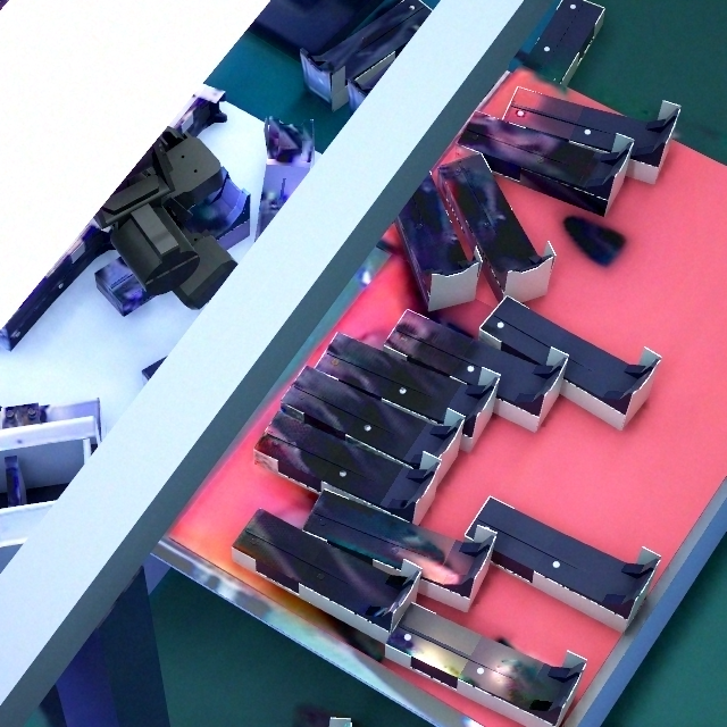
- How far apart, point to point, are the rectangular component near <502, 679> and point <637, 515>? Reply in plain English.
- A string stretched from the rectangular component near <502, 679> to point <637, 515> would measure 0.21 metres.
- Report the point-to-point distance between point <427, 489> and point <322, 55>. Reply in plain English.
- The estimated distance from point <322, 55> to point <427, 489> is 0.61 metres.
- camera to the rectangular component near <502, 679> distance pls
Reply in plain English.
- The distance from the camera to the rectangular component near <502, 679> is 1.89 metres.
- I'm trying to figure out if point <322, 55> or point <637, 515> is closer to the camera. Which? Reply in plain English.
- Depth-wise, of point <322, 55> and point <637, 515>, the nearer is point <637, 515>.
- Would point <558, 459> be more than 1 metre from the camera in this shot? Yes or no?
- yes
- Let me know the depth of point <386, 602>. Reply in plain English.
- From where the picture was taken, point <386, 602> is about 1.92 metres away.
